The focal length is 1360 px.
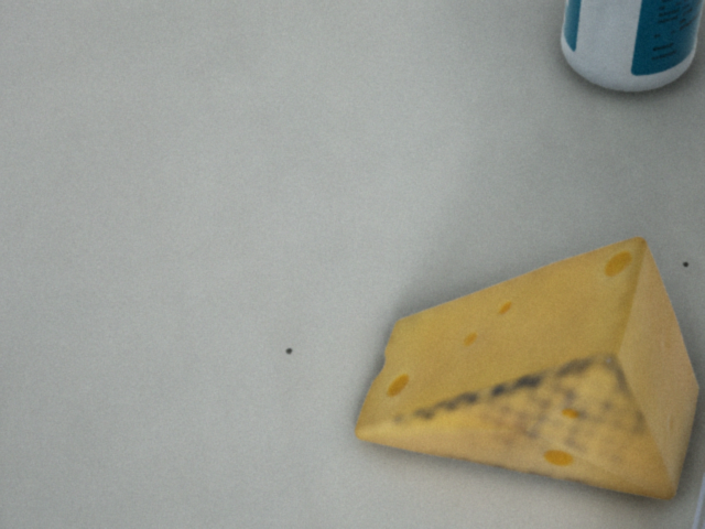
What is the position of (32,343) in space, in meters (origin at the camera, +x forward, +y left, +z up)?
(0.325, 0.077, -0.019)

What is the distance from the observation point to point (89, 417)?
1.022ft

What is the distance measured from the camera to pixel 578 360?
0.863 feet

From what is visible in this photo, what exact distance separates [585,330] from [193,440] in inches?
3.72

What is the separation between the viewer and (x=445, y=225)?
0.342 metres

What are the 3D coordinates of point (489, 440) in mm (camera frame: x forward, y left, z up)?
(290, -29, -38)

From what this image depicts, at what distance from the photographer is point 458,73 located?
376 mm

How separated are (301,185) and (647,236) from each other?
8.9 centimetres

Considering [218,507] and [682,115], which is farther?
[682,115]

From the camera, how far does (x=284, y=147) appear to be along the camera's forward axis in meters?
0.362

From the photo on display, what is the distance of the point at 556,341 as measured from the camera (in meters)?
0.272

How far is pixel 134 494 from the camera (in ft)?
0.980

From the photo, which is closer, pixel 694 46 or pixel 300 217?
pixel 300 217

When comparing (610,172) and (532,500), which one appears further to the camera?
(610,172)

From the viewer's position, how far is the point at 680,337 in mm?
294

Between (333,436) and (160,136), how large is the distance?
0.350 feet

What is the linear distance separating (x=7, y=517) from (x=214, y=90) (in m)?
0.136

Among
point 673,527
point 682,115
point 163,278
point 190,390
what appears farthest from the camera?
point 682,115

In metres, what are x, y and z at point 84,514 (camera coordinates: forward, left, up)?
(0.296, 0.058, -0.054)

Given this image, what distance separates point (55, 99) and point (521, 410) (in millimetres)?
171

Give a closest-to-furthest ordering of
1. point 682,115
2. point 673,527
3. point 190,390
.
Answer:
point 673,527
point 190,390
point 682,115

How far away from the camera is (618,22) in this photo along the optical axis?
350mm

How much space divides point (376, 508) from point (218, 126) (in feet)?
0.407
